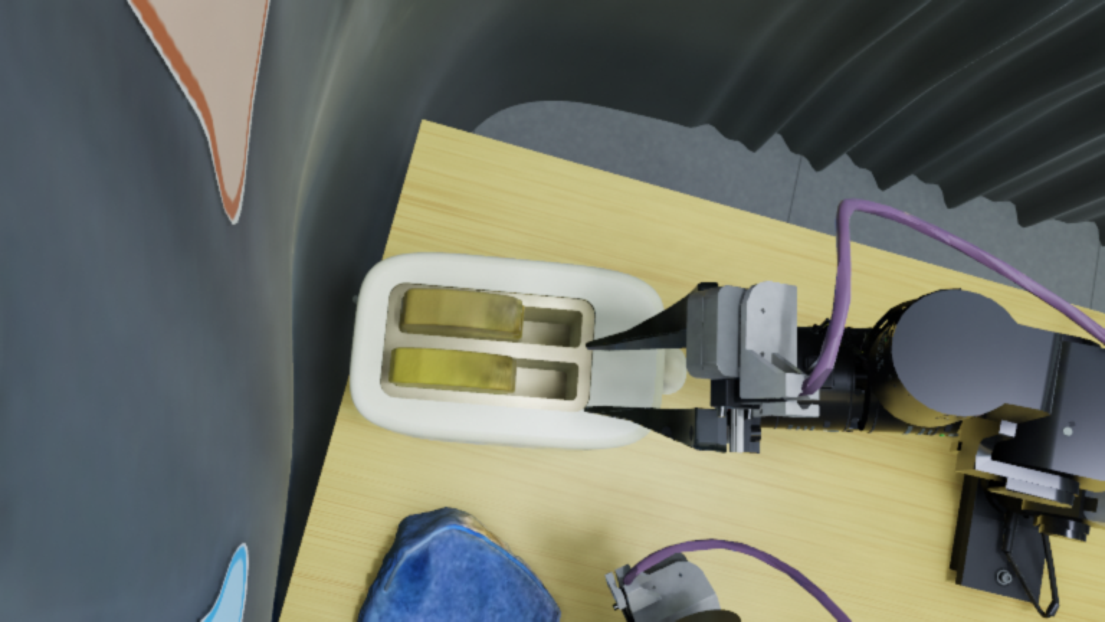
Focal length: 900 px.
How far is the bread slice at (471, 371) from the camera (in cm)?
61.4
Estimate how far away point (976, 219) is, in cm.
169.3
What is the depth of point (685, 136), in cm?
166.3
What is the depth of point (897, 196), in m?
1.68
